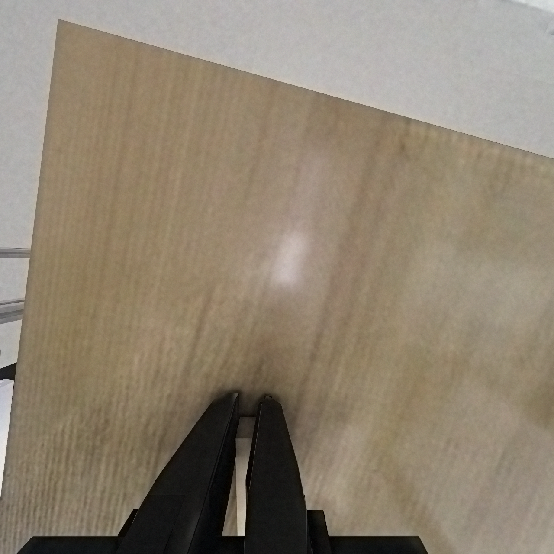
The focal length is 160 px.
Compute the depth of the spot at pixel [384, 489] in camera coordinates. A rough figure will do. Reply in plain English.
Approximately 0.09 metres.
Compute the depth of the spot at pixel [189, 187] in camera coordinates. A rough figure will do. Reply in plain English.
Approximately 0.07 metres.
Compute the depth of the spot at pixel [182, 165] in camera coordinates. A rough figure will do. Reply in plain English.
Approximately 0.07 metres.
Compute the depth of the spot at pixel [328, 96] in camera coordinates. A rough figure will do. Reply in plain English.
Approximately 0.07 metres.
